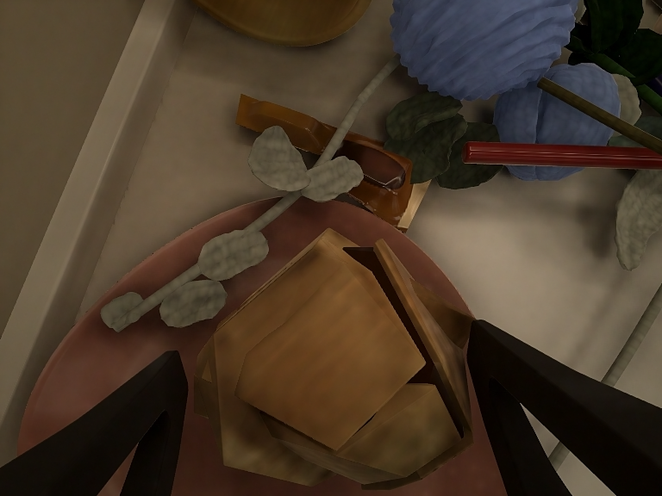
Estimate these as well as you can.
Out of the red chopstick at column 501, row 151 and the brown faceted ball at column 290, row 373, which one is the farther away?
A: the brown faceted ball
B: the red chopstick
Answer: B
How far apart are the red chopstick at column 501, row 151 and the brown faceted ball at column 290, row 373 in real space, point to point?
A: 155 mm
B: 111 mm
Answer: B
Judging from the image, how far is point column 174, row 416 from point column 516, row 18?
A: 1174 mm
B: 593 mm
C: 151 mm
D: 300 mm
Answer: C
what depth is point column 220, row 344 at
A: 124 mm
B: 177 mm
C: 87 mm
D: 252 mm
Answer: C
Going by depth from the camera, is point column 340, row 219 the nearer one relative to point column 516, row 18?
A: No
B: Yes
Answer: A
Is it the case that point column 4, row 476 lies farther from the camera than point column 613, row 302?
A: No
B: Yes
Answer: A
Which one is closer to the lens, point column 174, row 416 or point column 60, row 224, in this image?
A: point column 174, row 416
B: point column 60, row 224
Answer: A
